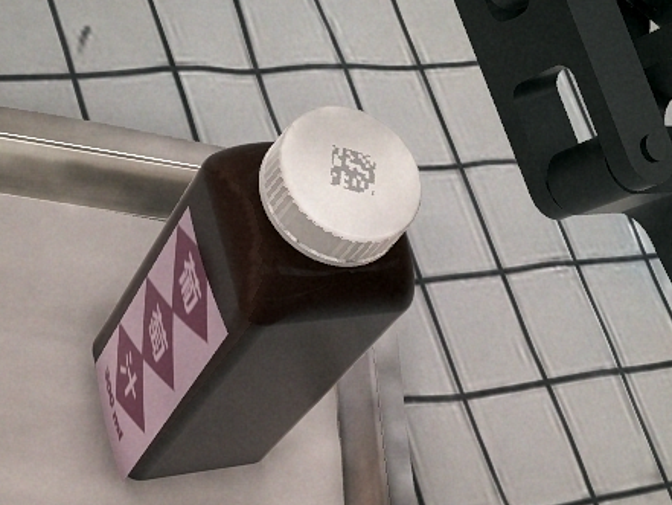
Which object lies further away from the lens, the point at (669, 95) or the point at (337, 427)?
point at (337, 427)
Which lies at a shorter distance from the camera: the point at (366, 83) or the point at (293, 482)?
point at (293, 482)
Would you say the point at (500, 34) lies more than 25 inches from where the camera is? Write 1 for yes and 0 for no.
0
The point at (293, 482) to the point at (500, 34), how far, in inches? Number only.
11.1
